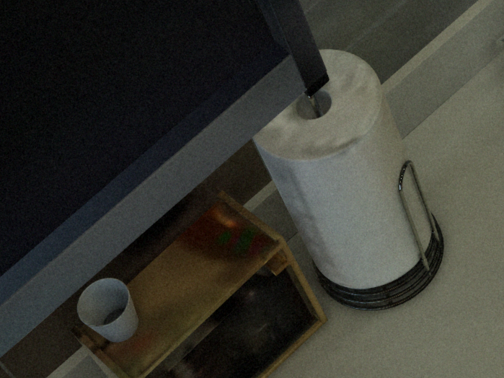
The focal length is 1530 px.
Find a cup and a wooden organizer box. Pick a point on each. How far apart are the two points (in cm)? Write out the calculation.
Cup: pixel (106, 300), depth ≈ 175.6 cm
Wooden organizer box: pixel (263, 310), depth ≈ 181.7 cm
Gap in the image plane ≈ 18.3 cm
Depth gap = 181.7 - 175.6 = 6.1 cm
Distance = √(gap in the image plane² + depth gap²) = √(18.3² + 6.1²) = 19.3 cm
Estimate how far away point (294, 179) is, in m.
1.682
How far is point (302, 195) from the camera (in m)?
1.708
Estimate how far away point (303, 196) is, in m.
1.708
